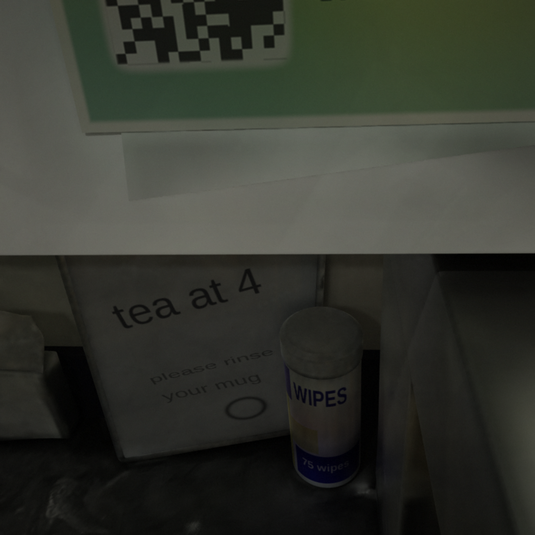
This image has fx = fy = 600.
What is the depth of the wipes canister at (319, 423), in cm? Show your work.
Real span ≈ 7.6 cm
Opposite edges: (289, 424), (360, 423)
Apparent span = √((360 − 289)² + (424 − 423)²) = 71 px
Distance = focal length × real span ÷ apparent span = 600 × 7.6 ÷ 71 = 64.2 cm
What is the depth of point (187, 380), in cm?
67.2
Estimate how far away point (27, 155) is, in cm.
23.6
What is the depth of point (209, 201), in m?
0.242
